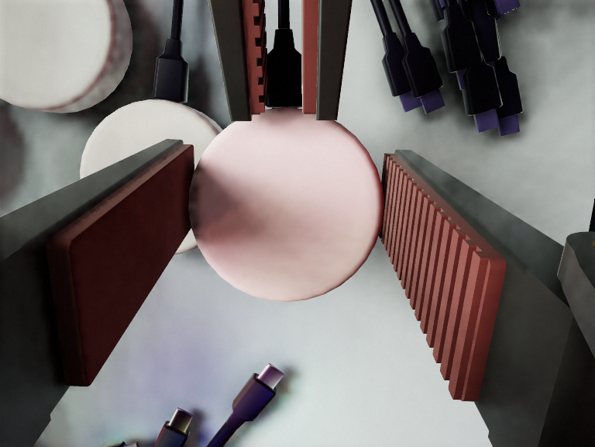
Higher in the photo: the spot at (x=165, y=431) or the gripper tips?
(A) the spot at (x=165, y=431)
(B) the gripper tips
B
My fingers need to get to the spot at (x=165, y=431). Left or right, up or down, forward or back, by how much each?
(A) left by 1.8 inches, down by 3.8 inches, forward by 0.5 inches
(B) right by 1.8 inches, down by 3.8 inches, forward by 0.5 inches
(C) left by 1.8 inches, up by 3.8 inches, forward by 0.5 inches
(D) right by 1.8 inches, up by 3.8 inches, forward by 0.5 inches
A
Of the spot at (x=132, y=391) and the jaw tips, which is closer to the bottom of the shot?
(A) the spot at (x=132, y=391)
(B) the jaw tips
A
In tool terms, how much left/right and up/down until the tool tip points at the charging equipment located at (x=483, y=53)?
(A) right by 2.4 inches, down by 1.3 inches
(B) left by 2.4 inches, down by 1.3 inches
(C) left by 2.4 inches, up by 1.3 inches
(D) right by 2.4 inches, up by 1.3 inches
D
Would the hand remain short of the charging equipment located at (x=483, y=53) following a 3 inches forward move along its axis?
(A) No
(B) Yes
A
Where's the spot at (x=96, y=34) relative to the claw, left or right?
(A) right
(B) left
B
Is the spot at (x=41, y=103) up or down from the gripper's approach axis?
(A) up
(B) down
A
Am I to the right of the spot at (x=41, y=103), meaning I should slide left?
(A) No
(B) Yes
B
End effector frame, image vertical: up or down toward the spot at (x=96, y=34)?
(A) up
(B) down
A
